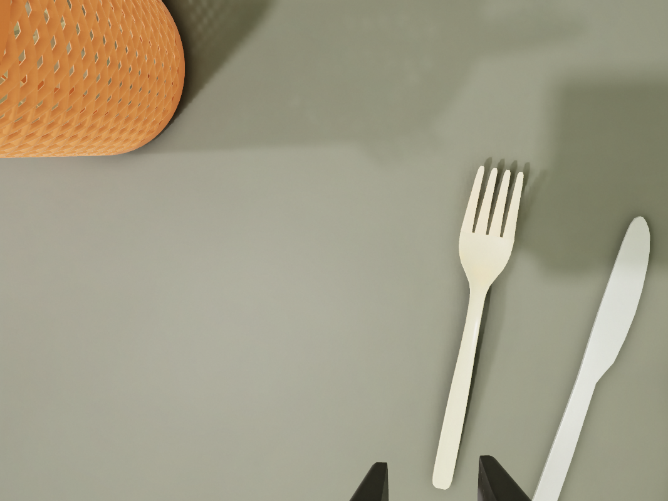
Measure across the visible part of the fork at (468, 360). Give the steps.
Real size ≈ 15.6 cm
Opposite edges: (449, 486), (497, 170)
Apparent size = √((497 - 449)² + (486 - 170)²) = 320 px
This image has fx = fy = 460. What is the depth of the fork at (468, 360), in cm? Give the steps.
Distance from the camera = focal length · real size / apparent size = 460 · 15.6 / 320 = 22.4 cm
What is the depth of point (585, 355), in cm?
21.7
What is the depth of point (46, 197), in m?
0.222
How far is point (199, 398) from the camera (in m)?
0.235
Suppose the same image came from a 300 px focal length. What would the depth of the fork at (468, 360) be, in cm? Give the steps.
Distance from the camera = focal length · real size / apparent size = 300 · 15.6 / 320 = 14.6 cm
